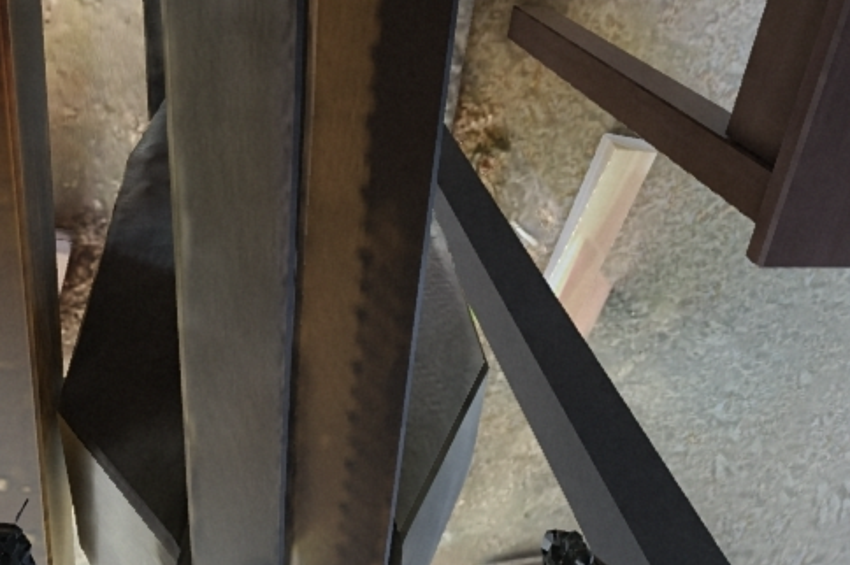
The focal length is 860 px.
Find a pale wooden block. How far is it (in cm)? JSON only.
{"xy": [583, 236], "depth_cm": 112.6}
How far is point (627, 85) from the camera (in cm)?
74.9
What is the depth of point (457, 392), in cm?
18.8
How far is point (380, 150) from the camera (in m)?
0.115
